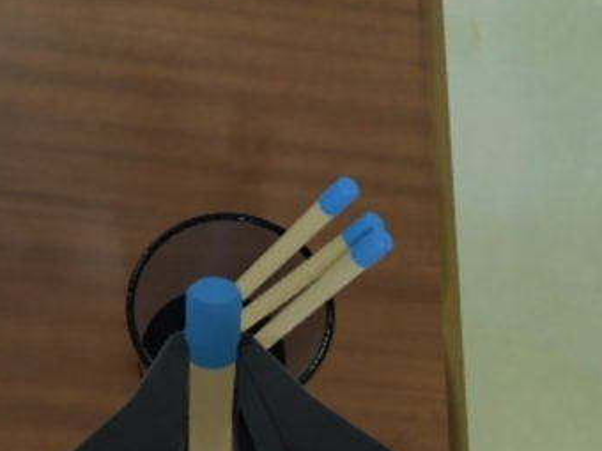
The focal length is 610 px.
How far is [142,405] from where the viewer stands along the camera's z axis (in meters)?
0.07

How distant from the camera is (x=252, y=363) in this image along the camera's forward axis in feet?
0.31

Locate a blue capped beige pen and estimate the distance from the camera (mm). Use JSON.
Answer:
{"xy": [317, 218], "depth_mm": 252}

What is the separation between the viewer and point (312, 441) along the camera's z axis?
6.8 centimetres

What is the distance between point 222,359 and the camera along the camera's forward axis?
103mm

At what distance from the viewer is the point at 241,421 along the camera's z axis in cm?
10.3
